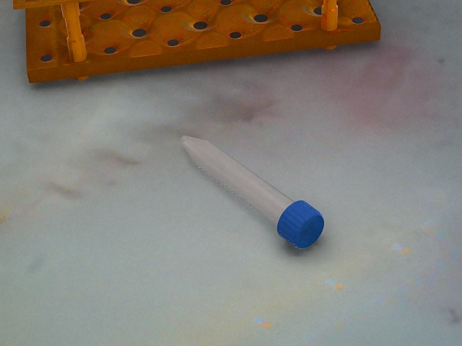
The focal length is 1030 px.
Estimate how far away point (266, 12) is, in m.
0.652
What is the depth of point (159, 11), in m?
0.651
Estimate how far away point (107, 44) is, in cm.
62.8
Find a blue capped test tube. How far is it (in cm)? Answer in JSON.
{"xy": [260, 196], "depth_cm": 52.1}
